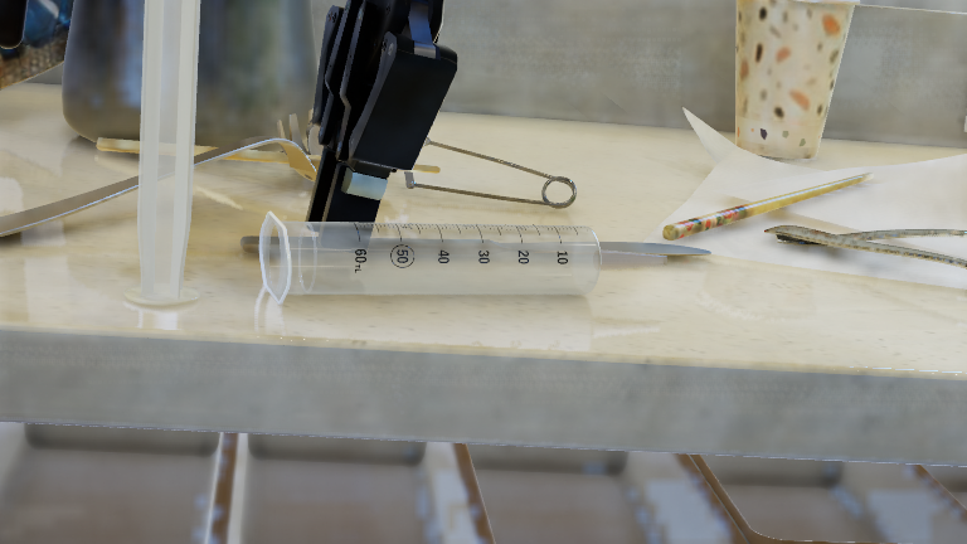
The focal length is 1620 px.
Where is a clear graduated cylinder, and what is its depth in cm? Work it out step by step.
Pixel: (505, 246)
Endpoints: (259, 257), (599, 272)
Size in pixels = √((599 - 259)² + (272 - 257)²) = 340 px
Real size ≈ 14.3 cm
Depth = focal length × real size / size in pixels = 1620 × 14.3 / 340 = 68.1 cm
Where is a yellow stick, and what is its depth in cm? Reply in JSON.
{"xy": [773, 203], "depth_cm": 89.0}
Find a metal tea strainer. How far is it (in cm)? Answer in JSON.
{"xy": [409, 180], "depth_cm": 89.0}
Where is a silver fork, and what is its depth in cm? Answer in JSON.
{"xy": [865, 244], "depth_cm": 80.3}
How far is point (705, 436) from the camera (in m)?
0.63
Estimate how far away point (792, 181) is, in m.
0.97
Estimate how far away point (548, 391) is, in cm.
61.7
